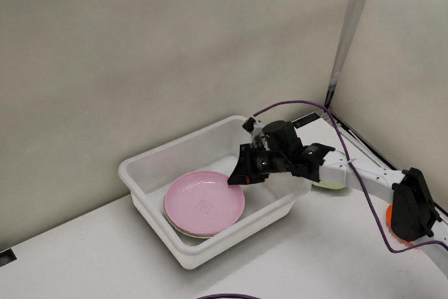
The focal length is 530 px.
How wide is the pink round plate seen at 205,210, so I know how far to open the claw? I'd put it at 0.20 m.
